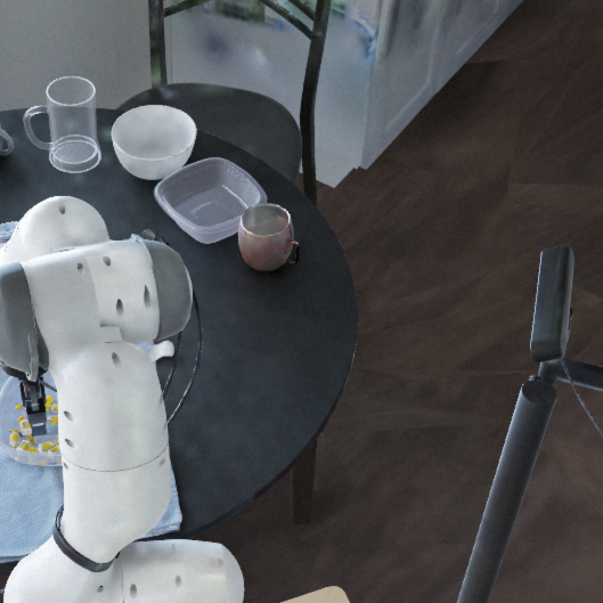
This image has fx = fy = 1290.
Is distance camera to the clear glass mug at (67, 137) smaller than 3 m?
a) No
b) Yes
b

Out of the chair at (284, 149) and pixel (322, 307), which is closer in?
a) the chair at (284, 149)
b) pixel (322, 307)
b

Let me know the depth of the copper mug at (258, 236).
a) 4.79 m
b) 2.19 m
b

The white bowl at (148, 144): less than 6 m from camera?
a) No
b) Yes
b

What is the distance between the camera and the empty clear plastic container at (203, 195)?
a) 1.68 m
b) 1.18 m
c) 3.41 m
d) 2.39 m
d

